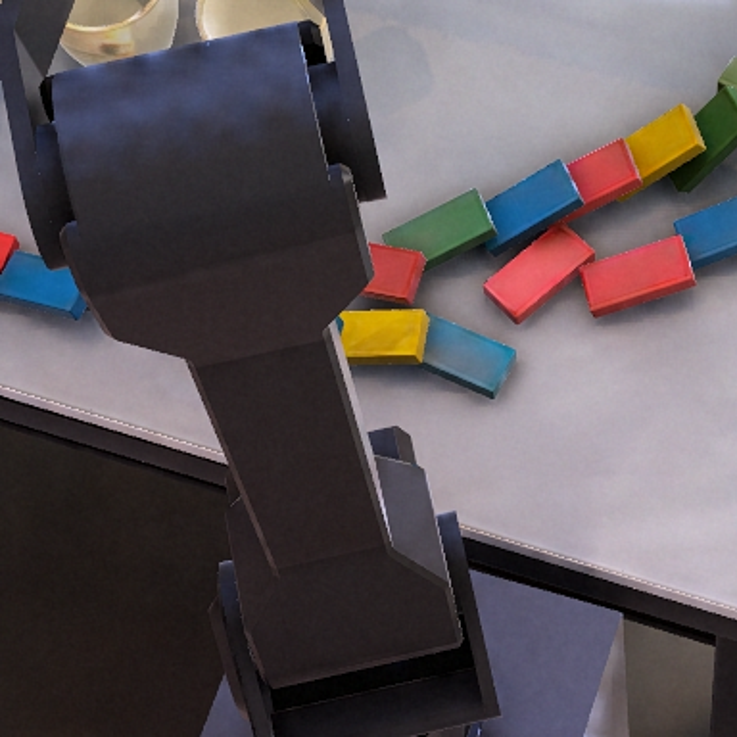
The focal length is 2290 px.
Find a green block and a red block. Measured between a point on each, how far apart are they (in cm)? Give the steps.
Green block: pixel (451, 237), depth ~ 94.1 cm
Red block: pixel (557, 269), depth ~ 93.8 cm
Offset across the image ~ 4.5 cm
Depth offset = 94.1 - 93.8 = 0.3 cm
Total distance = sqrt(offset across the image**2 + depth offset**2) = sqrt(4.5**2 + 0.3**2) = 4.5 cm
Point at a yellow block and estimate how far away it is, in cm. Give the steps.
Pixel: (380, 346)
Opposite edges: (384, 310), (384, 364)
Span in the image = 364 - 310 = 54 px
True span ~ 2.2 cm
Depth = focal length * true span / span in the image = 2290 * 2.2 / 54 = 93.3 cm
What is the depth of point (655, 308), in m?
0.937
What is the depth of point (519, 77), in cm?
98.9
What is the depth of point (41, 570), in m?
1.411
